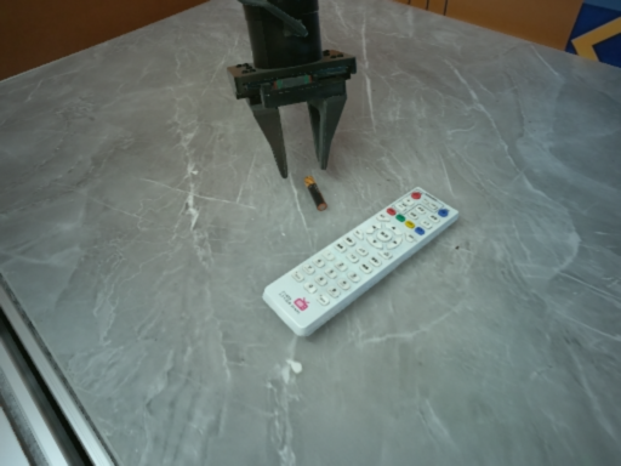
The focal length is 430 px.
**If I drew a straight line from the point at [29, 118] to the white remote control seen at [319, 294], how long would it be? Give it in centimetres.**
approx. 48.3 centimeters

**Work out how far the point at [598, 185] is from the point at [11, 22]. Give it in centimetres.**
approx. 82.8 centimeters

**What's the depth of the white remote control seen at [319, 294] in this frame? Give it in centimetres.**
approx. 32.1 centimeters

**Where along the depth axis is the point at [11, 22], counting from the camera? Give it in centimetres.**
approx. 66.8 centimeters

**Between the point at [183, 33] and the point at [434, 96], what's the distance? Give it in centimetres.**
approx. 43.5 centimeters

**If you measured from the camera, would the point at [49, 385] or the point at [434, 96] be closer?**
the point at [49, 385]

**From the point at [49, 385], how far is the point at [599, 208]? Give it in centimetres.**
approx. 48.8 centimeters

